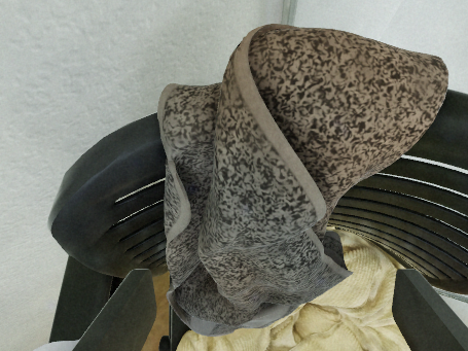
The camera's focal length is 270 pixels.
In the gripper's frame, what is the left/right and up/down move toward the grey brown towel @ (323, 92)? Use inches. The alignment correction needed for the grey brown towel @ (323, 92) in the gripper frame is 1.1 in right and 2.7 in up.
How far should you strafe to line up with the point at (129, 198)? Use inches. For the point at (129, 198): 4.1 in left.
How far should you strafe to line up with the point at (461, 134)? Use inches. For the point at (461, 134): 5.0 in right.
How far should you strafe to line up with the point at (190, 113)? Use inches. For the point at (190, 113): 1.8 in left.
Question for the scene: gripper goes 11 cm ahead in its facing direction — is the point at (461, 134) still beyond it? nope
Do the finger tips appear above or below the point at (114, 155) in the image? The finger tips appear below the point at (114, 155) in the image.
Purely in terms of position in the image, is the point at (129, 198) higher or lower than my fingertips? The point at (129, 198) is higher in the image.
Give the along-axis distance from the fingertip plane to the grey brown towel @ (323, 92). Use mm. 59 mm forward.
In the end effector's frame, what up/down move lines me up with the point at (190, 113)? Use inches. The gripper's vertical error to the point at (190, 113), expressed in its own frame, is 2.3 in up.
